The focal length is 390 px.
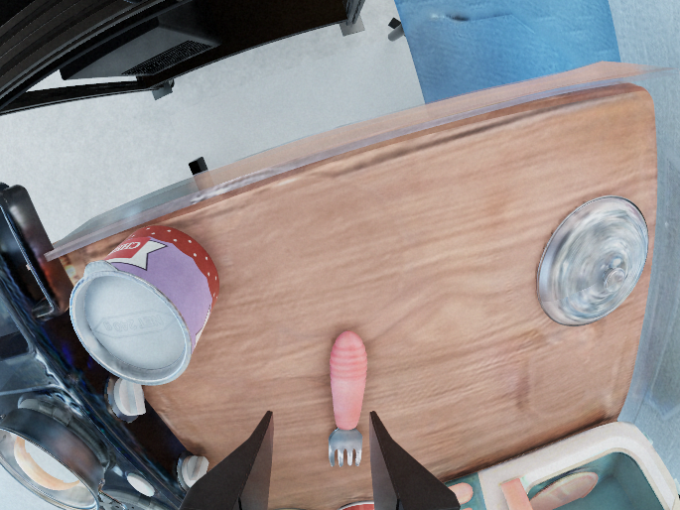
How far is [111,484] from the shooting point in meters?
0.254

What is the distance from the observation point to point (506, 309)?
8.97 inches

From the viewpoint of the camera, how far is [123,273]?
149mm

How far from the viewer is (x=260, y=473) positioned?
0.153 metres

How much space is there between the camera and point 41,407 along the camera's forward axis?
205 mm

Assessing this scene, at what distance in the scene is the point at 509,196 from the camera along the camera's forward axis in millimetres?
197

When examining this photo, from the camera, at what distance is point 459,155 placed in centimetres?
18.7

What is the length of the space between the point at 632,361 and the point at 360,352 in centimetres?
23.8

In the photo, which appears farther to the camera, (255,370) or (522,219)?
(255,370)

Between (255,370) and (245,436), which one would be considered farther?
(245,436)

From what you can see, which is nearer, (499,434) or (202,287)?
(202,287)

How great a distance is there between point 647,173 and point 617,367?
16.3 centimetres

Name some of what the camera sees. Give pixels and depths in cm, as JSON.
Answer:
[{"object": "stove knob", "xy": [131, 392], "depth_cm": 22.9}, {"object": "silver pot lid", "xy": [600, 253], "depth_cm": 19.8}, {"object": "utensil", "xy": [346, 404], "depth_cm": 23.7}]

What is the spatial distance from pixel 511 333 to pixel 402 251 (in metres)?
0.099

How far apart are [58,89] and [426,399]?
57.3 cm

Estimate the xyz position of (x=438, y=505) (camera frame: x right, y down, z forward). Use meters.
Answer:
(0.035, 0.088, 0.116)

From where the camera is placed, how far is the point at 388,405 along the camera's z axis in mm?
260

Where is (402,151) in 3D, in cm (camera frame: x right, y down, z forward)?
(3.1, -5.1, 18.6)
